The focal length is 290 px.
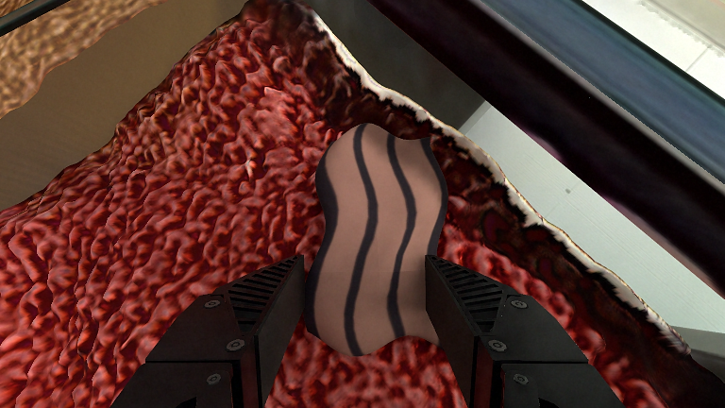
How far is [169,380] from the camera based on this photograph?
0.066 meters

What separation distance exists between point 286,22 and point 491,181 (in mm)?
181

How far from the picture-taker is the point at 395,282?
13.8cm

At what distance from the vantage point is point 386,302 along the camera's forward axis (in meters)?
0.138

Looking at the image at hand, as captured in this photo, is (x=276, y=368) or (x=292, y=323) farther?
(x=292, y=323)

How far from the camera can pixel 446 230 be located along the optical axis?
0.560 ft

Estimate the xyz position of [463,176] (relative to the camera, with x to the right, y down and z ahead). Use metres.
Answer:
(0.061, -0.017, 0.175)

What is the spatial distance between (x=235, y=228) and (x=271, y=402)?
0.098m

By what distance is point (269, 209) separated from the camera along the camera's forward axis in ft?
0.604

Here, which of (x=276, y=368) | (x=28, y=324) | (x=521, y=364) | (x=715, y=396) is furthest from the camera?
(x=28, y=324)

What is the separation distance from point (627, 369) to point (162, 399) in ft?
0.659

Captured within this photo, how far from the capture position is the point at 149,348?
0.501ft

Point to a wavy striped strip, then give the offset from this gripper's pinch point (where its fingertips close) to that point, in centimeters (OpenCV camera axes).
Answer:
(359, 283), offset (-0.3, 0.0, -1.4)

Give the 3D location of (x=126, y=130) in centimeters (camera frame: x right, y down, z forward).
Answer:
(-16.8, -5.2, 20.7)

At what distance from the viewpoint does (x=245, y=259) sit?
172 millimetres

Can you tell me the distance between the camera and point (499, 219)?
17.7 centimetres

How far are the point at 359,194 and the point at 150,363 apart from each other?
0.354 ft

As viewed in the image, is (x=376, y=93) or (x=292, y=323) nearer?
(x=292, y=323)
